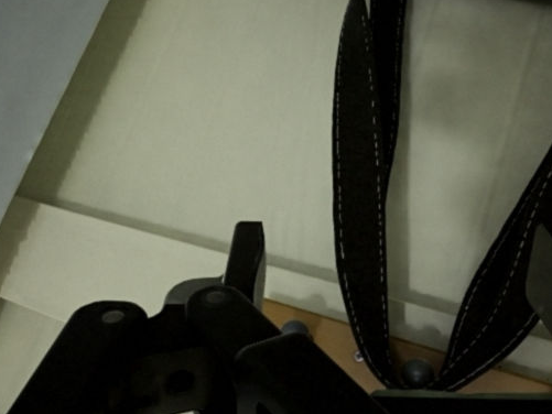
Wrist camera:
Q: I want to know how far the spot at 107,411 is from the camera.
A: 11.6 cm
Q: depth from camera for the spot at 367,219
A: 38.9 cm
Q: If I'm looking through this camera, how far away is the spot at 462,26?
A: 50.2 cm
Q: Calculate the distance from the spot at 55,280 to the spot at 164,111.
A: 18.1 cm
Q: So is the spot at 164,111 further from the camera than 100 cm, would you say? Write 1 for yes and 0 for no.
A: 0
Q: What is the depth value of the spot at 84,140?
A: 60.9 cm
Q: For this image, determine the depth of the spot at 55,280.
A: 53.0 cm
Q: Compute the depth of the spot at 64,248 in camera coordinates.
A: 54.0 cm
